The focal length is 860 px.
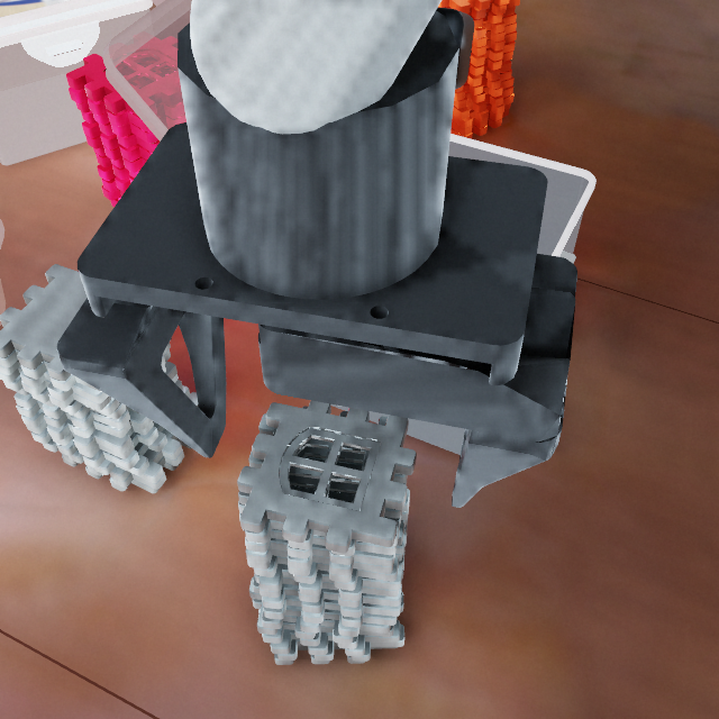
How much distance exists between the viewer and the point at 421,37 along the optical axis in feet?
0.574

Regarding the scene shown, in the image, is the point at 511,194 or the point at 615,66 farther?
the point at 615,66

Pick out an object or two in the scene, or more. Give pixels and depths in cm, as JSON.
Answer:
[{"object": "plain grey tile", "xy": [94, 462], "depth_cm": 36.4}, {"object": "grey grid block", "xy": [381, 484], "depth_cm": 27.9}]

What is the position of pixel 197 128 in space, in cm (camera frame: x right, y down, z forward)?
(-3.2, -4.6, 17.2)

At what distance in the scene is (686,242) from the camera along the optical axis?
1.646ft

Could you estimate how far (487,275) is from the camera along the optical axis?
193 mm

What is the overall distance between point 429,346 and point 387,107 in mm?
52

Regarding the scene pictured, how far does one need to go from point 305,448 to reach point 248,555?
0.139ft

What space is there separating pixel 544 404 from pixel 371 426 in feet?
0.365

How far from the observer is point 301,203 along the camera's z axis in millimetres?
170

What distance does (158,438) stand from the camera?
1.239 feet

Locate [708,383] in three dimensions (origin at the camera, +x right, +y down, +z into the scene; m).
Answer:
(0.173, 0.012, 0.429)

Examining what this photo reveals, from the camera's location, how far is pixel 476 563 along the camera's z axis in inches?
14.28

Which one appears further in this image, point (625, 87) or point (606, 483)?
point (625, 87)

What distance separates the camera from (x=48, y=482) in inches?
15.35

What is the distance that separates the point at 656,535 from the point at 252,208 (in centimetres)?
27.0

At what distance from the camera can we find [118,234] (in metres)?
0.204

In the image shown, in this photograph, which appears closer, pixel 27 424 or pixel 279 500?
pixel 279 500
